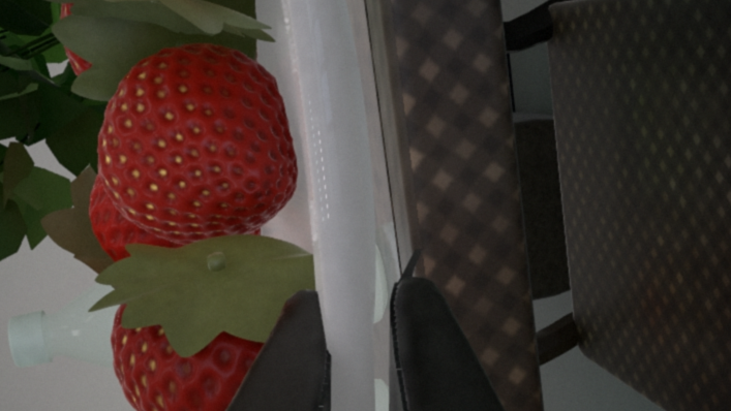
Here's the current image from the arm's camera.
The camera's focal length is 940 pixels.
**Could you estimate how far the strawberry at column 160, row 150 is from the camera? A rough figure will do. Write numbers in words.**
fourteen centimetres

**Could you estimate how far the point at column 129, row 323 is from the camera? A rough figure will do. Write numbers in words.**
twelve centimetres

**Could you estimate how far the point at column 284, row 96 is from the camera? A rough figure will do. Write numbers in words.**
fifteen centimetres

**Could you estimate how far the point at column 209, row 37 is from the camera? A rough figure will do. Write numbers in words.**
sixteen centimetres

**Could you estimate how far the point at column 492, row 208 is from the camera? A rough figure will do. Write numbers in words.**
fifty-two centimetres

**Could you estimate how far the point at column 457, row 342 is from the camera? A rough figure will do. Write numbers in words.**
eight centimetres

